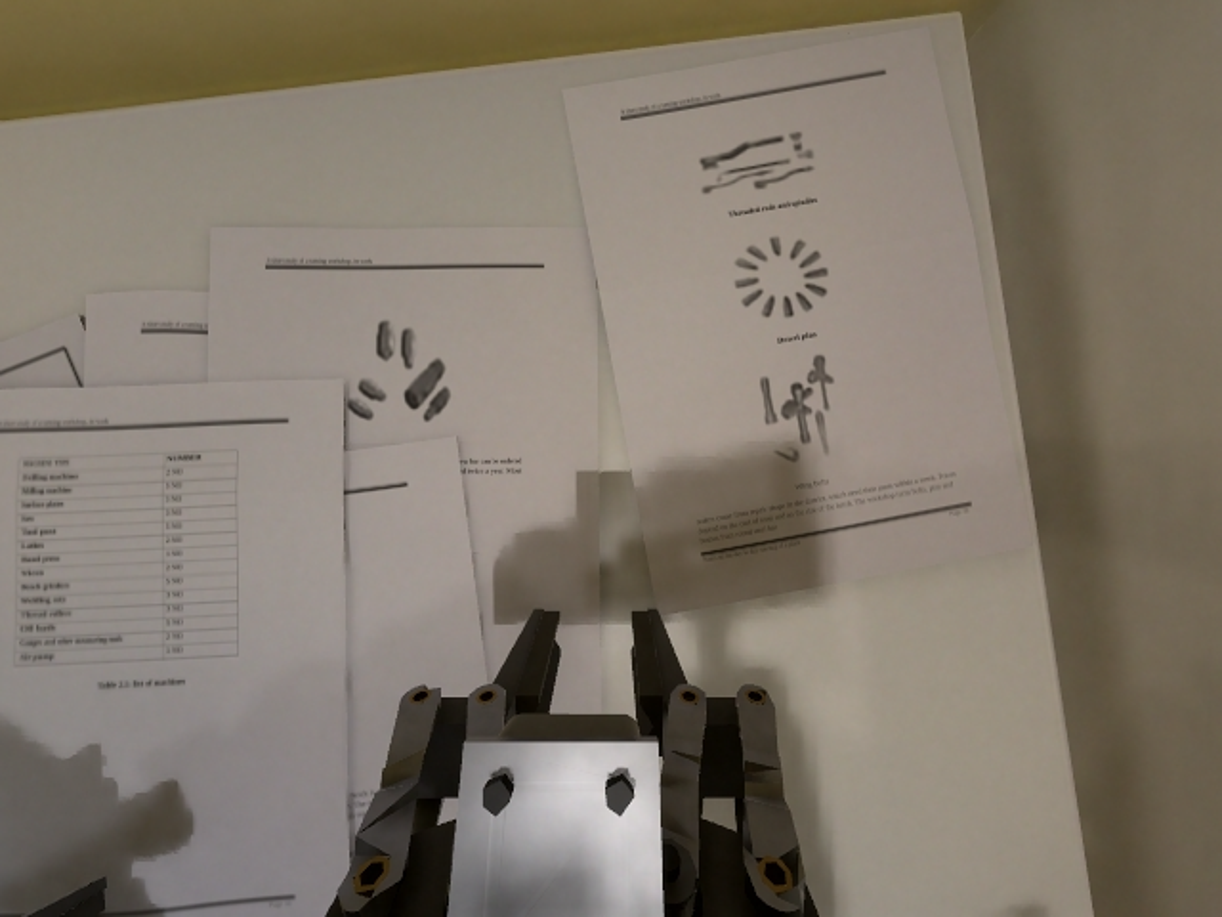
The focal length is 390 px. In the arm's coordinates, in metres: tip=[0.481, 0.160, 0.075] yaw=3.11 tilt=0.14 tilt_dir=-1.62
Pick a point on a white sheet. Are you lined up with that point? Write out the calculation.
White sheet: at (296, 298)
Spot straight below the gripper: (598, 606)
Error right in the picture: about -0.165 m
Error up in the picture: about 0.167 m
Picture right, in the arm's axes = (cos(yaw), sin(yaw)) = (cos(3.11), sin(3.11)) = (-1.000, 0.032)
Picture up, in the arm's axes = (-sin(yaw), cos(yaw)) = (-0.032, -1.000)
Move = error right * picture right + error up * picture up = -0.165 * (-1.000, 0.032) + 0.167 * (-0.032, -1.000) = (0.160, -0.172) m
Goal = tip + move = (0.481, 0.160) + (0.160, -0.172) = (0.641, -0.012) m
Length of the move = sqrt(0.160^2 + (-0.172)^2) = 0.235 m
Lined up (within 0.02 m)? 0.235 >= 0.02, so no
